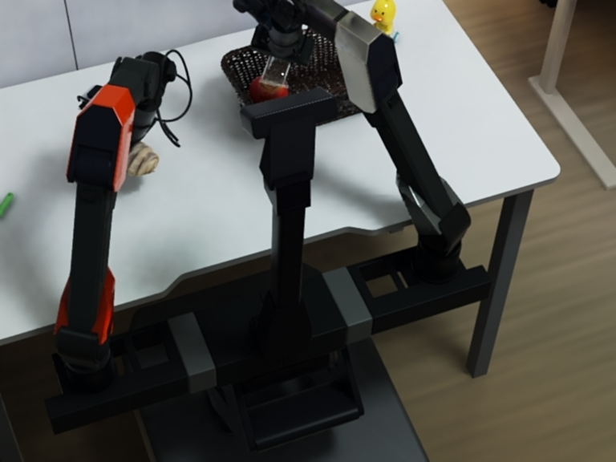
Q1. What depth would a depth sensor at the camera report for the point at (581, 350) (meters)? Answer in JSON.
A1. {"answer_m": 2.86}

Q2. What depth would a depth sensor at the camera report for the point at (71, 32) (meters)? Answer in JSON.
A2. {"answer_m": 2.31}

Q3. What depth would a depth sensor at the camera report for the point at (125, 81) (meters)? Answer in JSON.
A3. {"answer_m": 1.85}

